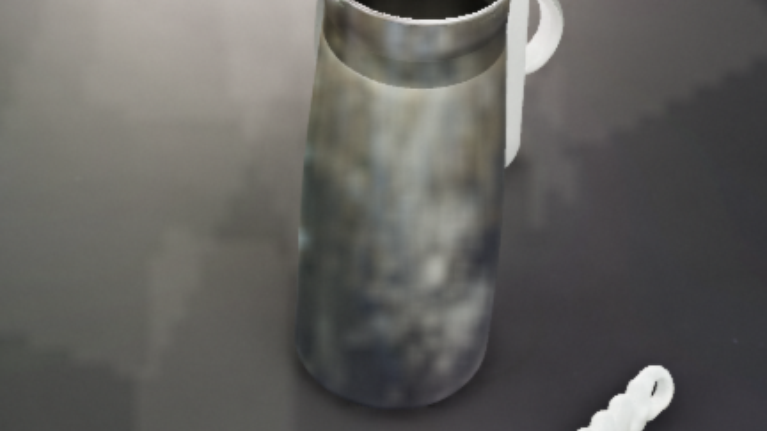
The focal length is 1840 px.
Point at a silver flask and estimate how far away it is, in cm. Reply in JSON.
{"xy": [370, 325], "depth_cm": 83.1}
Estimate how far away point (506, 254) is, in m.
0.951
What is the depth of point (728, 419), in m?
0.870
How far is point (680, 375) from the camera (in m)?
0.891
